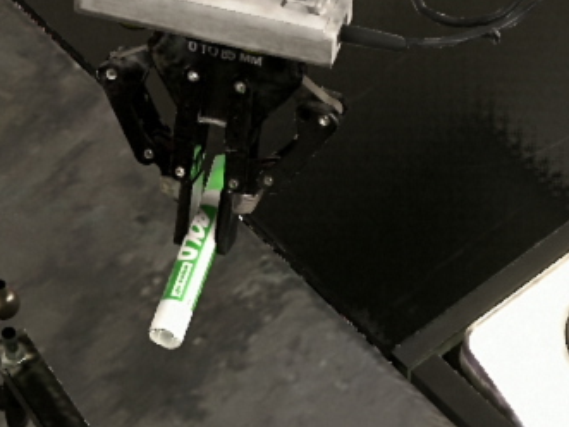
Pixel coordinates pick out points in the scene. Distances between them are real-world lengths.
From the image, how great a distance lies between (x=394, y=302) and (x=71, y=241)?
0.190 m

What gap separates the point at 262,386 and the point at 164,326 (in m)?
0.114

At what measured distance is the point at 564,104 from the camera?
5.912 ft

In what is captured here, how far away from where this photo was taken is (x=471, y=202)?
5.781 ft

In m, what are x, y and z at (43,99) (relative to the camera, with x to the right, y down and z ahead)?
(-0.142, -0.068, 1.822)

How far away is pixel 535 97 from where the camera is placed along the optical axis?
1.805m

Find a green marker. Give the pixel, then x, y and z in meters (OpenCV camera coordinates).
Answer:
[177,300], at (-0.056, 0.045, 1.613)

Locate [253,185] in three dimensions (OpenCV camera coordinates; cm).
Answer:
(-1.6, -1.5, 162.4)

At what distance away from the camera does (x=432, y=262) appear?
68.43 inches

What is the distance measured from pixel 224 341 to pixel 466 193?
168 mm

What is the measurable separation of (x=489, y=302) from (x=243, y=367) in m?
0.142

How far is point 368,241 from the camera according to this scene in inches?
68.81

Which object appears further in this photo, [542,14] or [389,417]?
[542,14]

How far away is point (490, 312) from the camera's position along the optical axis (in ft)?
5.621

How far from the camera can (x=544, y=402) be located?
1.708m

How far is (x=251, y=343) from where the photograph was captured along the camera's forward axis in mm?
1717
